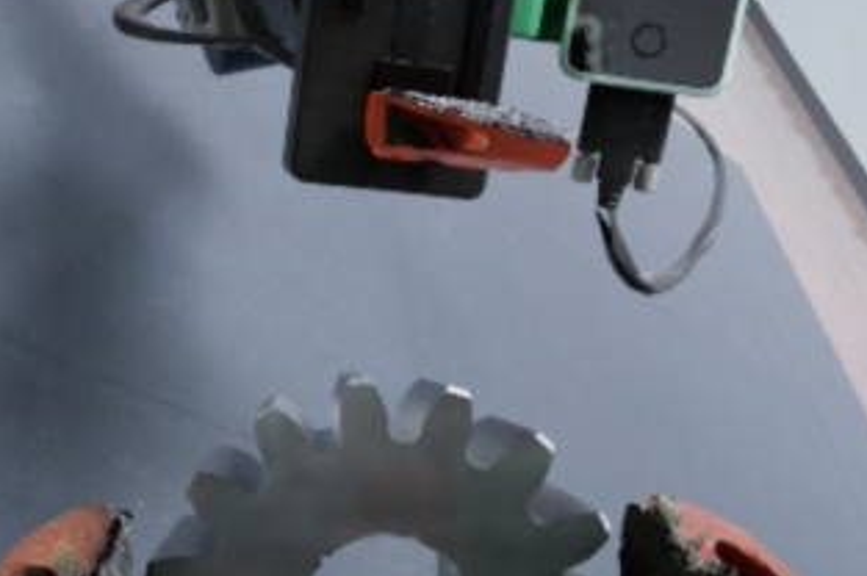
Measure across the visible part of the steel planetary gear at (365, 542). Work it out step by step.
True size: about 4.0 cm
Edges: (161, 542), (603, 542)
Apparent size = 603 - 161 = 442 px
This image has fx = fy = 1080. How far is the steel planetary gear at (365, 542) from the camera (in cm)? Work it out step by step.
Distance = focal length * true size / apparent size = 1080 * 4.0 / 442 = 9.8 cm
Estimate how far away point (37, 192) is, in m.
0.407
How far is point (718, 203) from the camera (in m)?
0.358
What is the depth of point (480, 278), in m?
0.572
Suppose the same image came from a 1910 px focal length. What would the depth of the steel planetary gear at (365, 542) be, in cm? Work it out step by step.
Distance = focal length * true size / apparent size = 1910 * 4.0 / 442 = 17.3 cm
